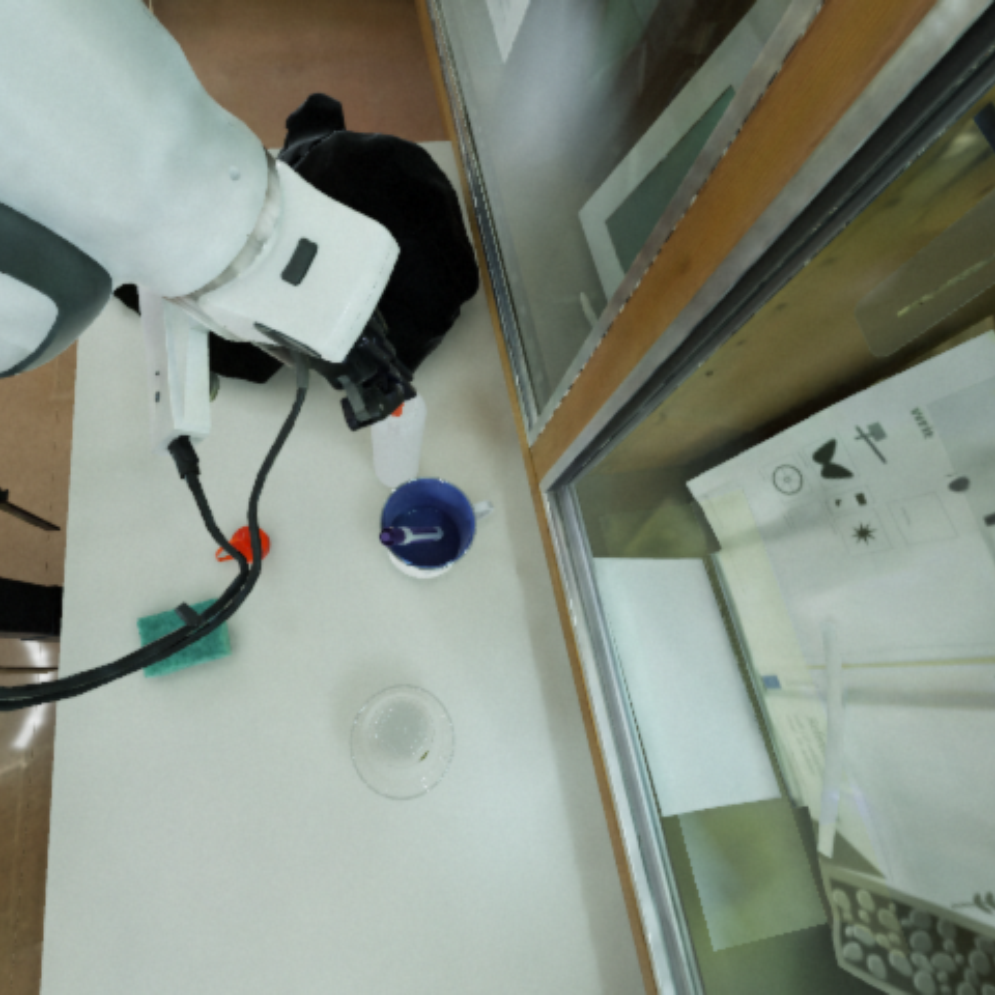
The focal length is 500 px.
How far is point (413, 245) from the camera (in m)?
0.562
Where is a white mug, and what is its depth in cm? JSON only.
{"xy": [434, 556], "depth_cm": 57.7}
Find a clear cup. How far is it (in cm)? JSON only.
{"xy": [411, 761], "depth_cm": 50.3}
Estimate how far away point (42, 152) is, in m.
0.157
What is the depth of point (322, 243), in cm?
22.3
